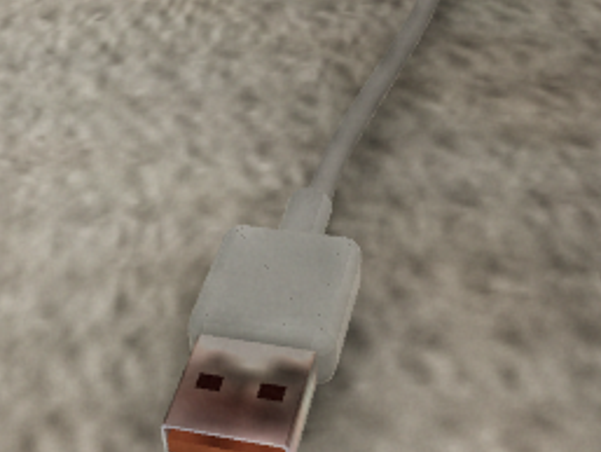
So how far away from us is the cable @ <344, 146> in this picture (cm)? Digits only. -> 13.7
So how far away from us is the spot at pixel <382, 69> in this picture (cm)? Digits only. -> 15.0
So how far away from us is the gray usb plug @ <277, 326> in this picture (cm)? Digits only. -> 10.8
